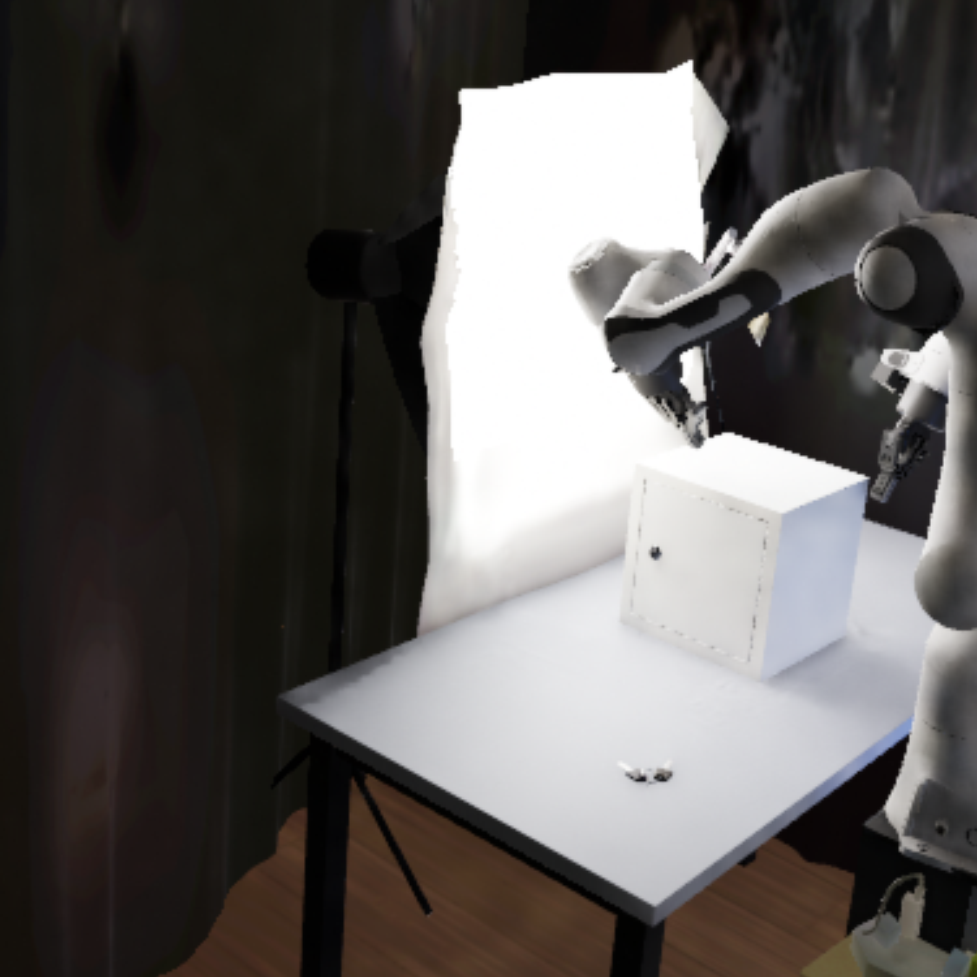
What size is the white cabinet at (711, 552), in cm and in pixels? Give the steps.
True size ≈ 33.2 cm
Endpoints: (628, 540), (853, 574)
Size in pixels = √((853 - 628)² + (574 - 540)²) = 228 px
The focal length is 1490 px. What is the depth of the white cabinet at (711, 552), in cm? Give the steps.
Distance from the camera = focal length × true size / size in pixels = 1490 × 33.2 / 228 = 217.0 cm
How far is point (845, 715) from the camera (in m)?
1.966
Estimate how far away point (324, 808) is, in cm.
190.0
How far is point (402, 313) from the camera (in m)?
2.475
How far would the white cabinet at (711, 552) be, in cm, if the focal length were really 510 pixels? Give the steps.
Distance from the camera = focal length × true size / size in pixels = 510 × 33.2 / 228 = 74.3 cm
